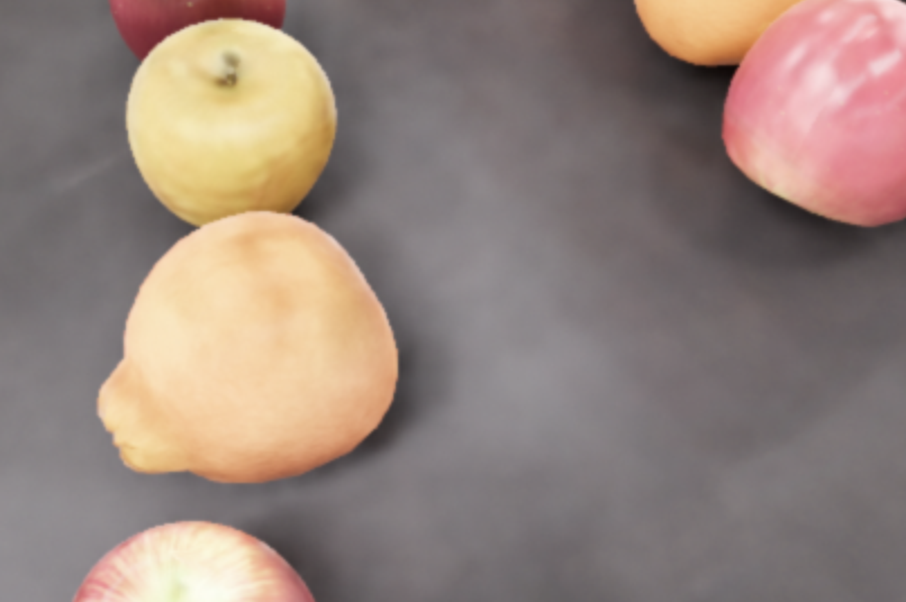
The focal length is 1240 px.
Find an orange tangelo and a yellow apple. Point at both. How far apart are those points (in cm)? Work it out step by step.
Orange tangelo: at (255, 331), depth ≈ 38.9 cm
Yellow apple: at (201, 131), depth ≈ 47.0 cm
Offset across the image ≈ 8.6 cm
Depth offset = 47.0 - 38.9 = 8.1 cm
Distance = √(offset across the image² + depth offset²) = √(8.6² + 8.1²) = 11.8 cm
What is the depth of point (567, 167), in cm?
56.3
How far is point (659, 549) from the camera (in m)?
0.451
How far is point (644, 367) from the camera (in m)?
0.499
